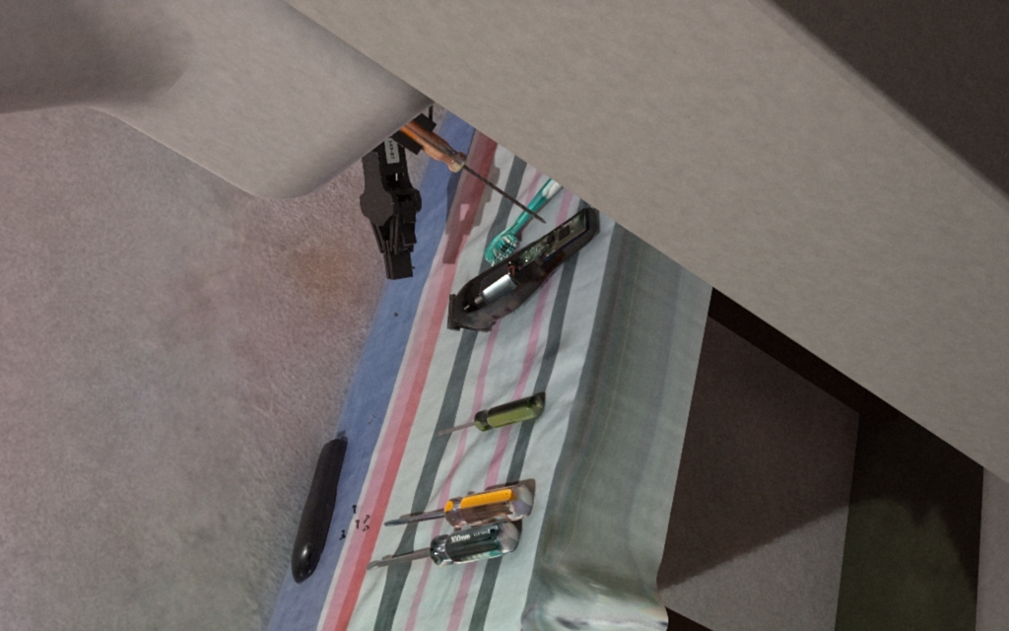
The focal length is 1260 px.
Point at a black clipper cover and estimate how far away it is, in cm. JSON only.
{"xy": [326, 460], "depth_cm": 111.0}
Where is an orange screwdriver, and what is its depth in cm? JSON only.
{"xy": [413, 129], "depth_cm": 87.0}
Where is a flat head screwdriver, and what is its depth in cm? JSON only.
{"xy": [502, 544], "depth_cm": 80.3}
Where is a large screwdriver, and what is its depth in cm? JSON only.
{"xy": [491, 513], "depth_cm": 82.6}
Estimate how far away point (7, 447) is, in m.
0.987
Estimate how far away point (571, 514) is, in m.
0.804
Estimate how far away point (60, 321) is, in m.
1.039
